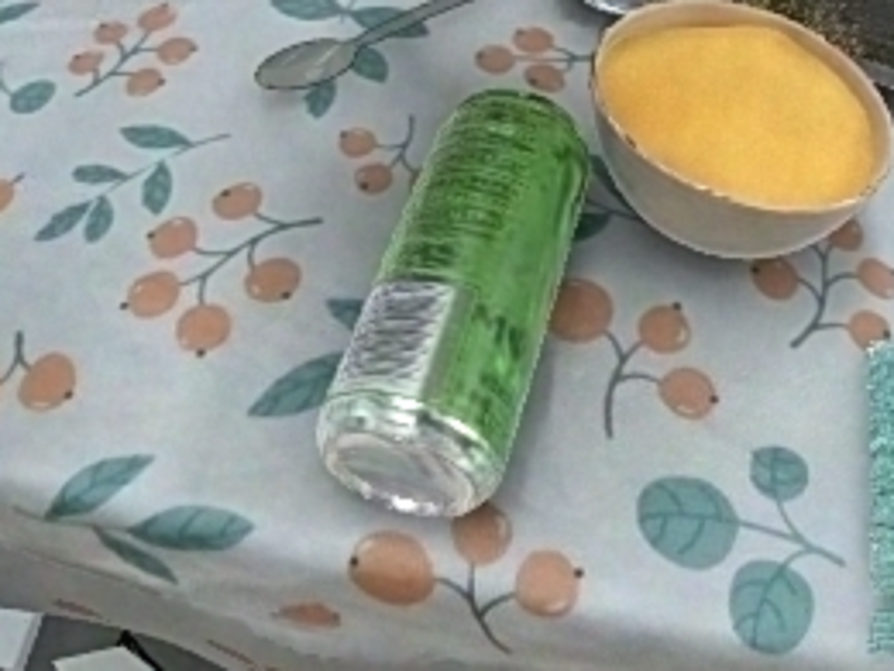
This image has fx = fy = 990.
Planning a pinch grasp: is the green can seen at [452, 263] narrower than the 10 cm finger gap? Format: JSON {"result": true}
distance camera the green can seen at [452, 263]
Answer in cm. Format: JSON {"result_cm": 28.7}
